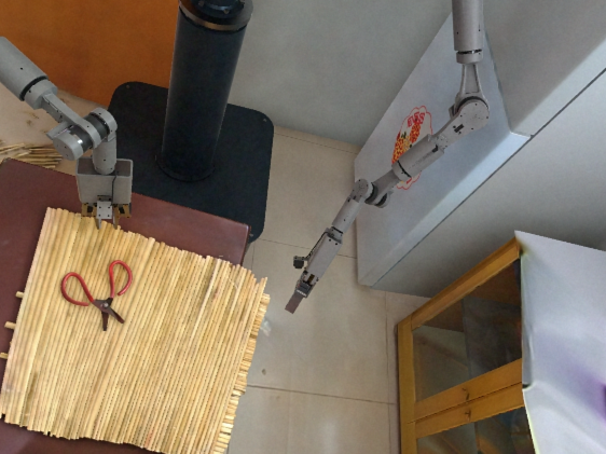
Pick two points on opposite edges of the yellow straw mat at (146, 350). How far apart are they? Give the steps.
Physical span ≈ 48.0 cm
Opposite edges: (19, 310), (246, 382)
Span in the image = √((246 − 19)² + (382 − 310)²) = 238 px
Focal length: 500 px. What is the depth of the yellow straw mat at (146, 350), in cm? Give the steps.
Distance from the camera = focal length × physical span / span in the image = 500 × 48.0 / 238 = 100.8 cm
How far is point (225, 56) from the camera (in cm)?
114.3
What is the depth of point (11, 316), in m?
1.002
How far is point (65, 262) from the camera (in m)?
1.067
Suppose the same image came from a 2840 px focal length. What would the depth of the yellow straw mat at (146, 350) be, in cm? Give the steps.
Distance from the camera = focal length × physical span / span in the image = 2840 × 48.0 / 238 = 572.8 cm
